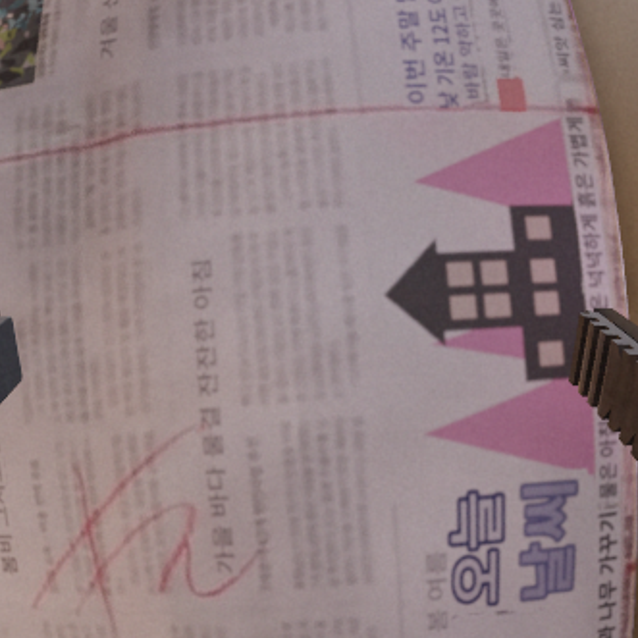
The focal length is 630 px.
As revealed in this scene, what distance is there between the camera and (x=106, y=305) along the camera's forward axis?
0.194 meters

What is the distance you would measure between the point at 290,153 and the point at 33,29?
11.2 cm

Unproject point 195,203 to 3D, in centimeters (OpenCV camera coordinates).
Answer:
(-3.9, -3.7, 19.6)

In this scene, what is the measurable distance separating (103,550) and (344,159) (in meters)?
0.146

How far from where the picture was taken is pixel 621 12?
0.683 ft

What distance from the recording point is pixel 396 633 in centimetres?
18.2

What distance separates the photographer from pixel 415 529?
18.4 cm

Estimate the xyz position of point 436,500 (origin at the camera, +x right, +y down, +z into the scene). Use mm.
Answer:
(36, 55, 185)

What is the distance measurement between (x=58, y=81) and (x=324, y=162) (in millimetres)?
100

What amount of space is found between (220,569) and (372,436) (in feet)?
0.207

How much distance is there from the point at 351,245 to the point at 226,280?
39mm

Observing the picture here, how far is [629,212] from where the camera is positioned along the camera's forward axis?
7.90 inches

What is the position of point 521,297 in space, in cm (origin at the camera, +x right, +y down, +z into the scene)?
(6.2, -0.7, 18.9)

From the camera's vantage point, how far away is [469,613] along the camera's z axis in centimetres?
18.3

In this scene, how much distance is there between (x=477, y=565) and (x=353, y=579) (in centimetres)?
3.9

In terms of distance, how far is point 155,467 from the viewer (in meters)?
0.187

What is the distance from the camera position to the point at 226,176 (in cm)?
19.6

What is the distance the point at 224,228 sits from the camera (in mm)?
194
